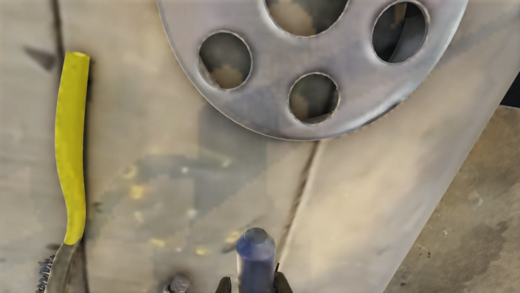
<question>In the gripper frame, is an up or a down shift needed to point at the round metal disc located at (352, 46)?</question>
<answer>Up</answer>
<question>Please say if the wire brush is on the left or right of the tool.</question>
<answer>Left</answer>
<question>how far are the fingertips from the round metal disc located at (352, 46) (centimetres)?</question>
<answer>10.0 centimeters</answer>
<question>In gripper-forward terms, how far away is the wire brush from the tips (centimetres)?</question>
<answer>3.6 centimeters</answer>
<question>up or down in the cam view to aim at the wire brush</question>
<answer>Up</answer>
